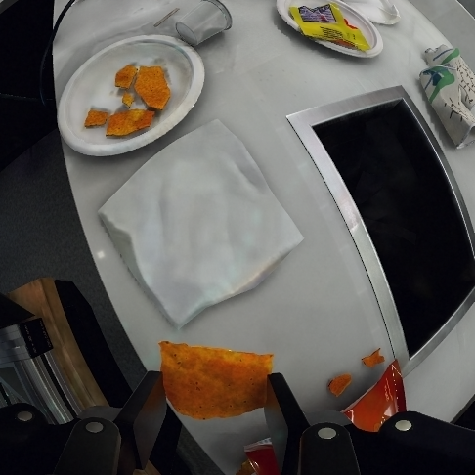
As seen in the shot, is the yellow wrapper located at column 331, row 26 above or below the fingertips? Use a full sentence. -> In the shot, the yellow wrapper located at column 331, row 26 is above the fingertips.
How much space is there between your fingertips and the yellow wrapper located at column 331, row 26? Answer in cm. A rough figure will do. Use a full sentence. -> The separation between the fingertips and the yellow wrapper located at column 331, row 26 measures 35 cm.
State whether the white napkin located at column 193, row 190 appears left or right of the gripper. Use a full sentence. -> From the hand's current position, the white napkin located at column 193, row 190 is to the left.
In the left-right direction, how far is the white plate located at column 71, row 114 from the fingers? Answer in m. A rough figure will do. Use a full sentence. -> Centering the tool tip on the white plate located at column 71, row 114 calls for a sideways translation of 0.15 m left.
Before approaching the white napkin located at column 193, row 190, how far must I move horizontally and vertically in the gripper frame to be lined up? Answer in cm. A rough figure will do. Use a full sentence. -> The in-plane displacement from the gripper axis to the white napkin located at column 193, row 190 amounts to 2 cm left and 11 cm up.
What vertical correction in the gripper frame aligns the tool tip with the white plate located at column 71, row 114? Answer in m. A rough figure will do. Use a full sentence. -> The gripper's vertical error to the white plate located at column 71, row 114, expressed in its own frame, is 0.19 m up.
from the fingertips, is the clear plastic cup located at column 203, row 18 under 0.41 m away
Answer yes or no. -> yes
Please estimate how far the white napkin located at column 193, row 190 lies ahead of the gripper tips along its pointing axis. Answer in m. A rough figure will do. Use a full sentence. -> The axial distance from the jaws to the white napkin located at column 193, row 190 is 0.09 m.
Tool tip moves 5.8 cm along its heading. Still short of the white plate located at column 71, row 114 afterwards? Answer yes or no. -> yes
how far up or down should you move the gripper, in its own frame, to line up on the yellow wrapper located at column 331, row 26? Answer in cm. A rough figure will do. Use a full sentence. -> The up/down move of the end effector in its own frame that lines it up with the yellow wrapper located at column 331, row 26 is 32 cm up.
